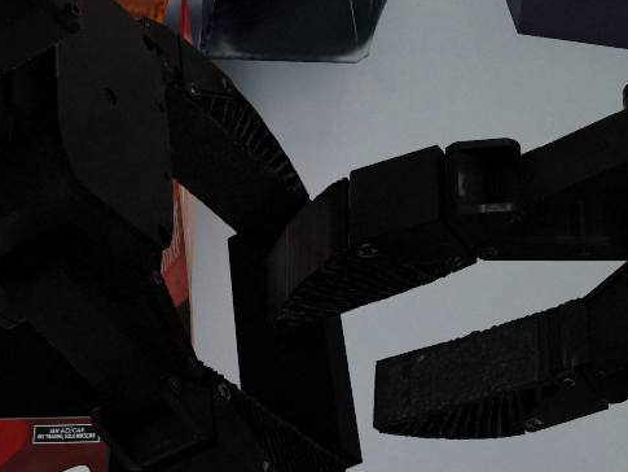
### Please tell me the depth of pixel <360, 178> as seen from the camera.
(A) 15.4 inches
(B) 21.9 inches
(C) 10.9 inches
B

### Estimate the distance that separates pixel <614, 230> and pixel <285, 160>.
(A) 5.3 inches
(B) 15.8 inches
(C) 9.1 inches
A

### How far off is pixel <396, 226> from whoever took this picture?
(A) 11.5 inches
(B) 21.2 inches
B

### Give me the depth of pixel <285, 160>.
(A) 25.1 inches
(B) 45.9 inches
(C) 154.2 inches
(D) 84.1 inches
A

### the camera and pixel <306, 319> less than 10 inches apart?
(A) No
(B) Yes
A

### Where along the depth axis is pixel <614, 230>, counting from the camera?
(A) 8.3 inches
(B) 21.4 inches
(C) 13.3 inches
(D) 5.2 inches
B

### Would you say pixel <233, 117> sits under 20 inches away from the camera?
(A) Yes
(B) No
B

